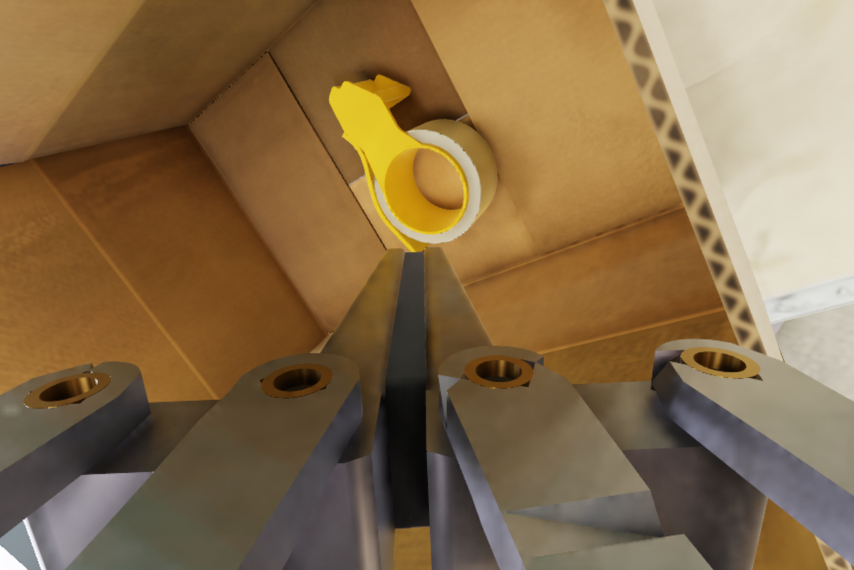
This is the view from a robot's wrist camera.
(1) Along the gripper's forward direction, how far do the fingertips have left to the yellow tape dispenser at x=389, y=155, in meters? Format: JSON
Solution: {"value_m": 0.283}
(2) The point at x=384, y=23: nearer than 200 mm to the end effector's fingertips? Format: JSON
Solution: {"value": false}
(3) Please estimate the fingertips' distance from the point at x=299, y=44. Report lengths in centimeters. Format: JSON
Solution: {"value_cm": 39.7}
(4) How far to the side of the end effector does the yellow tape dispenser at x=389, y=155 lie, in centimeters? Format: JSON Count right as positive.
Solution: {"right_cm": -2.4}
